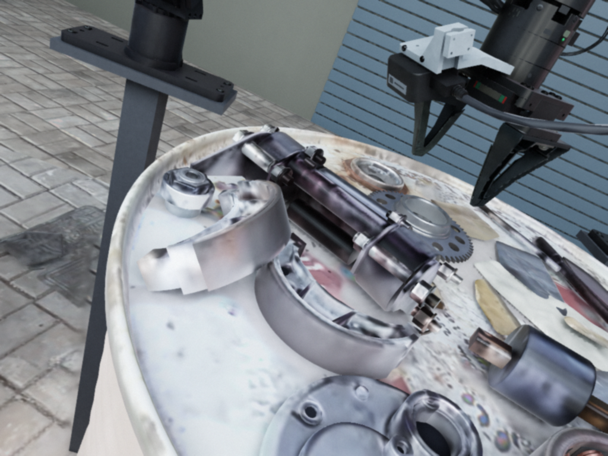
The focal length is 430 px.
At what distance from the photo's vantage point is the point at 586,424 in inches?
11.15

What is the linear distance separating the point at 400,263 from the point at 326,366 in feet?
0.260

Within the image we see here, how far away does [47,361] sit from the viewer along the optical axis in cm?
111.4

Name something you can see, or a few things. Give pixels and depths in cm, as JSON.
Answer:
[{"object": "black starter motor", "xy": [380, 258], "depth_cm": 27.3}, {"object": "grey sandpaper", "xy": [535, 272], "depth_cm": 44.5}, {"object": "hex nut", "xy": [184, 183], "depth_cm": 29.1}, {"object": "grey brake shoe", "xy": [207, 256], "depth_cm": 22.5}]

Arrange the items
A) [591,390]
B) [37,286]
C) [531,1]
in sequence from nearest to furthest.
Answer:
[591,390], [531,1], [37,286]

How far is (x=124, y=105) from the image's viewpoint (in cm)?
54.8

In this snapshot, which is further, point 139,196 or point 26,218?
point 26,218

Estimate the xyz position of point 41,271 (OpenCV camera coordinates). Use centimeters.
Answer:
(-82.8, 13.8, 135.5)

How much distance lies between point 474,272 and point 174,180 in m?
0.283

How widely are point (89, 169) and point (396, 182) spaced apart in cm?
179.8

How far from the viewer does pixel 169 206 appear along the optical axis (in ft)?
0.990

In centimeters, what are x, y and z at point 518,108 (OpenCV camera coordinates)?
(16.2, -9.0, 32.5)

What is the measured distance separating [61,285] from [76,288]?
45 mm

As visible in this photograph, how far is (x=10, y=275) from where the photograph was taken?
1.300 m

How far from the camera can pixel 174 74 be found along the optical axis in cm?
51.9

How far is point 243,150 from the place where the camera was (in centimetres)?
33.3

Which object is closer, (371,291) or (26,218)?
(371,291)

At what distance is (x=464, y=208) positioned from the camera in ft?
1.726
